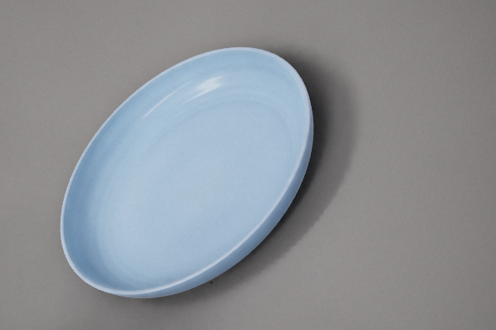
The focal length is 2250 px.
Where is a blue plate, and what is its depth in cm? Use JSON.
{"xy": [184, 131], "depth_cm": 154.2}
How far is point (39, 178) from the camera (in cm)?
161.5
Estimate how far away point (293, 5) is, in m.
1.56
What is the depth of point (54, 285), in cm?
153.4
